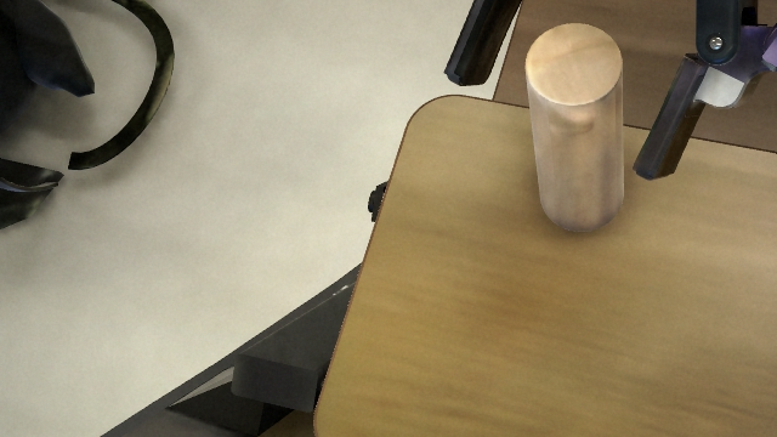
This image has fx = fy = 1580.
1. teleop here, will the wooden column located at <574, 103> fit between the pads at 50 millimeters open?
Yep.
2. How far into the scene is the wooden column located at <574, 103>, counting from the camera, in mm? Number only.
472
